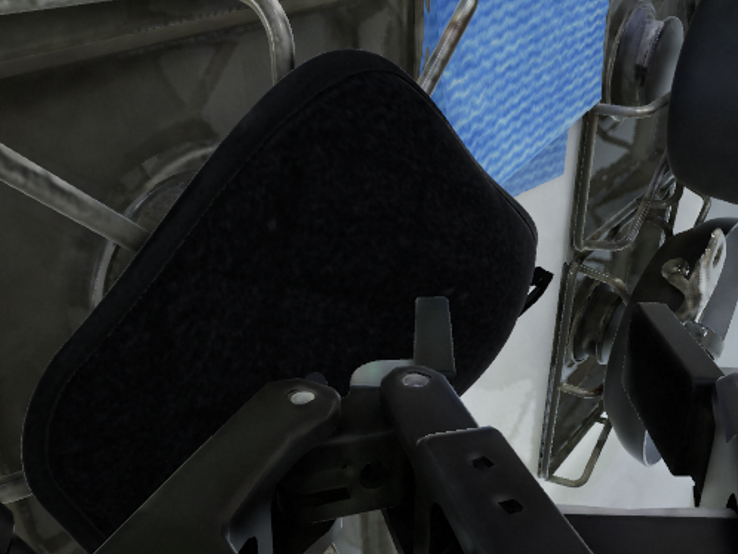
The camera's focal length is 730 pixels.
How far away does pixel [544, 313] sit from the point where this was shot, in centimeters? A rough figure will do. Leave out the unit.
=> 51
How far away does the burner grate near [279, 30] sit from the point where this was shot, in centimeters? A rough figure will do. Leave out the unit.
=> 20
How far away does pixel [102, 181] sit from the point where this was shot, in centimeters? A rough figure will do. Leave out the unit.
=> 23
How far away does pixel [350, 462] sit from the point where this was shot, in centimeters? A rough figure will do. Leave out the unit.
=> 12
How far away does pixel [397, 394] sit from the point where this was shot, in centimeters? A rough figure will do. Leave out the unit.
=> 12
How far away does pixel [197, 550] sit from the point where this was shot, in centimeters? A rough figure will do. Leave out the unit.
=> 8
